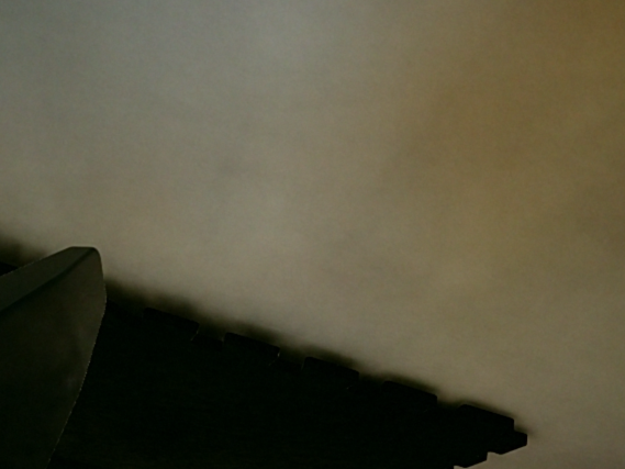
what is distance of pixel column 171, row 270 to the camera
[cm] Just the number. 44.9
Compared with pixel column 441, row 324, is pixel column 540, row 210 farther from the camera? no
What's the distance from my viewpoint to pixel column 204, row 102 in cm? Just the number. 28.0
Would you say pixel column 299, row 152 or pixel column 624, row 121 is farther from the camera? pixel column 299, row 152
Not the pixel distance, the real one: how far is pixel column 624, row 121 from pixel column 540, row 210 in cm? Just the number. 6.1
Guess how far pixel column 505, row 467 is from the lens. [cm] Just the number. 62.8
